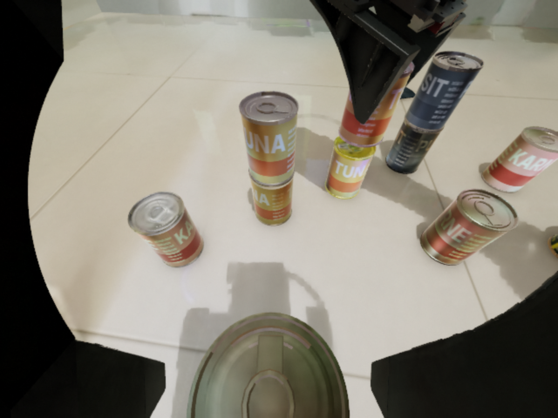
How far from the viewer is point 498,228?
0.215 m

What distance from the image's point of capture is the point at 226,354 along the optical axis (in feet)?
0.280

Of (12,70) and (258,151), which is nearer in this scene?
(12,70)

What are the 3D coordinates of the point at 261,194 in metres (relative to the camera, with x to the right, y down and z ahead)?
(-0.021, -0.017, 0.263)

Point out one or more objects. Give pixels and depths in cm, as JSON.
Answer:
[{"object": "small yellow label can", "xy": [356, 163], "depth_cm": 28.2}, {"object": "silver top small can", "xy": [162, 221], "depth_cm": 22.3}, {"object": "small dark can", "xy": [412, 144], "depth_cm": 33.0}]

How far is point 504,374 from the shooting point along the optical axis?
0.041 m

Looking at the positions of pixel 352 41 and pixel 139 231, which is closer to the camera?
pixel 352 41

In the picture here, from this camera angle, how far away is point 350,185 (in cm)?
31.5

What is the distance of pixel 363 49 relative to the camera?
0.191 meters

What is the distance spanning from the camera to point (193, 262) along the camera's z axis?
0.277 metres

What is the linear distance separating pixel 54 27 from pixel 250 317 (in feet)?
0.311

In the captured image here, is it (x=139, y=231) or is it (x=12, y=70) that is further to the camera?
(x=139, y=231)

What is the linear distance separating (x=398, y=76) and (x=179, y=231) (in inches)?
9.52

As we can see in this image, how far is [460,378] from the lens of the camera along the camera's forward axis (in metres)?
0.050

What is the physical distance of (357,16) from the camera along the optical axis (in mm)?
166

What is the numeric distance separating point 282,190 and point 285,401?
19.9 centimetres

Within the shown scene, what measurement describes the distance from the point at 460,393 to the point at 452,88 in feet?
1.065

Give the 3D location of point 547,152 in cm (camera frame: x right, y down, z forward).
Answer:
(34.3, -7.2, 28.8)
